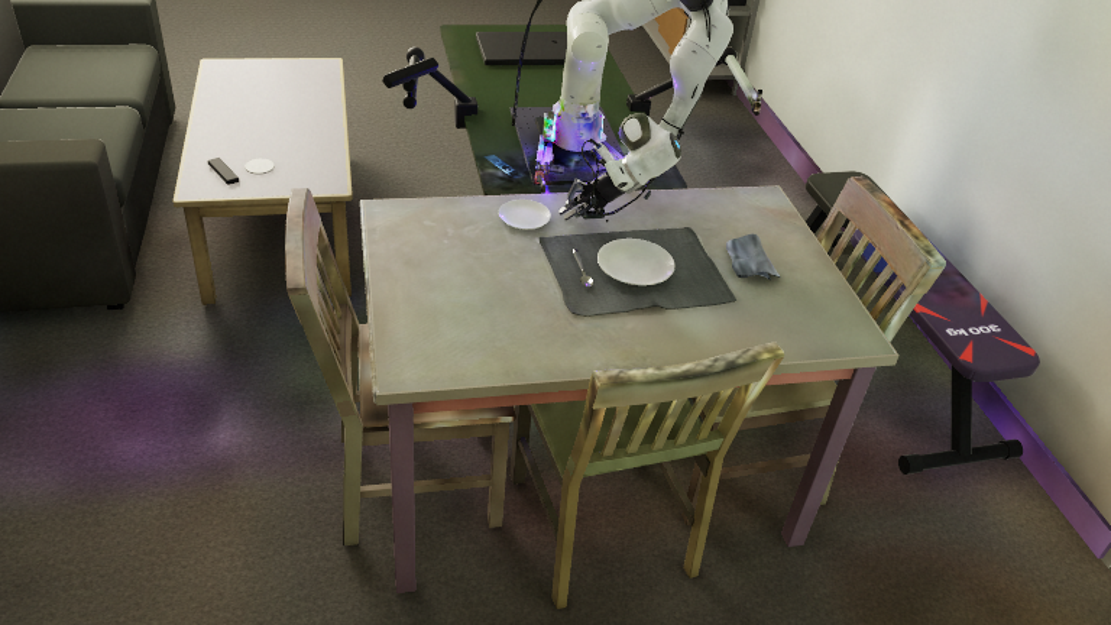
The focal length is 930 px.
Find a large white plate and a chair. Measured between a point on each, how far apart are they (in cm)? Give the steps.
Large white plate: pixel (641, 268), depth: about 235.1 cm
Chair: pixel (339, 339), depth: about 238.0 cm
Offset across the image: about 79.0 cm
Depth offset = 238.0 - 235.1 = 2.9 cm
Total distance = sqrt(offset across the image^2 + depth offset^2) = sqrt(79.0^2 + 2.9^2) = 79.1 cm
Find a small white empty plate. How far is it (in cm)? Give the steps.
Location: (518, 210)
Opposite edges: (499, 214), (551, 214)
Apparent size = 551 - 499 = 52 px
True size: about 13.9 cm
Distance = focal length * true size / apparent size = 930 * 13.9 / 52 = 248.6 cm
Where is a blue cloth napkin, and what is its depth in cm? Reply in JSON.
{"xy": [750, 256], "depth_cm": 238.8}
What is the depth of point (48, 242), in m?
2.95
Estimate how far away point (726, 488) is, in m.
2.83
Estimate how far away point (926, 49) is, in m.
3.38
